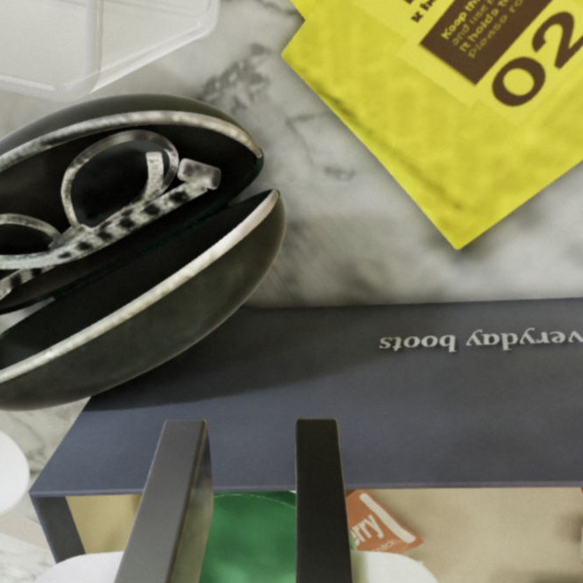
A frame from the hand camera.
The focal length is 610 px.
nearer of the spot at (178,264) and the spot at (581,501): The spot at (178,264)
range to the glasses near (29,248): 266 mm
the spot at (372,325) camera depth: 264 mm
